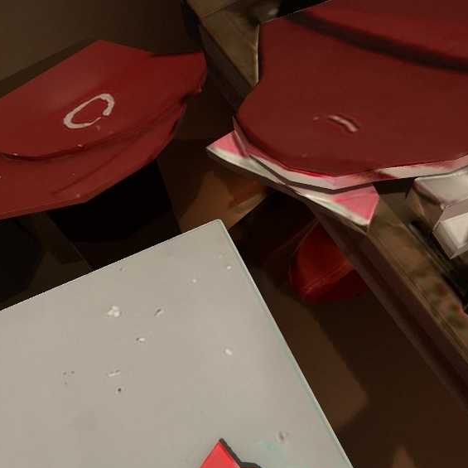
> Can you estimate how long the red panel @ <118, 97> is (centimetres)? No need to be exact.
26
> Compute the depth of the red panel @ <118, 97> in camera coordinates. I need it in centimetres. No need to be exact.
64
